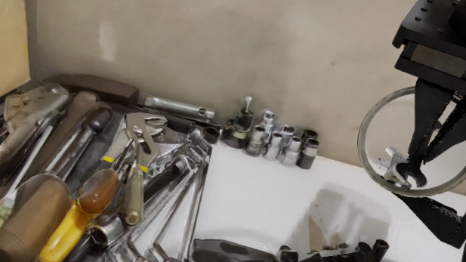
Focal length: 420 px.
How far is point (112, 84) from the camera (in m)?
0.568
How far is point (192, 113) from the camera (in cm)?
57.2
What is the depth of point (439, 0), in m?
0.274
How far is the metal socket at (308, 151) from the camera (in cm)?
56.4
